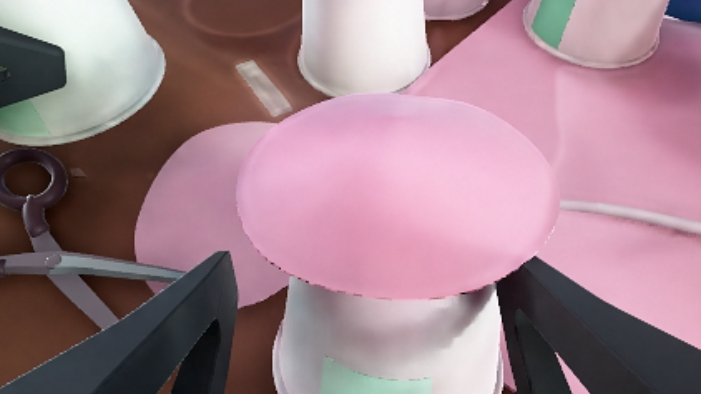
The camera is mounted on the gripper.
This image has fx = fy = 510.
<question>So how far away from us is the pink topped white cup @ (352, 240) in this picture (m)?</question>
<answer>0.098</answer>
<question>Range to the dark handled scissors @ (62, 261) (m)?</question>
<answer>0.198</answer>
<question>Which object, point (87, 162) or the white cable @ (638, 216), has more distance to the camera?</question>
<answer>point (87, 162)</answer>
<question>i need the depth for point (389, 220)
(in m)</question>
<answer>0.100</answer>
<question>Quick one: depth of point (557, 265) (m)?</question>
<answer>0.188</answer>
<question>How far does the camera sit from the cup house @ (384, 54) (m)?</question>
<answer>0.234</answer>
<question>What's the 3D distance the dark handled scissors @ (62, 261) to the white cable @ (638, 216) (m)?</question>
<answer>0.220</answer>
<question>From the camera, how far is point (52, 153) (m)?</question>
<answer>0.240</answer>
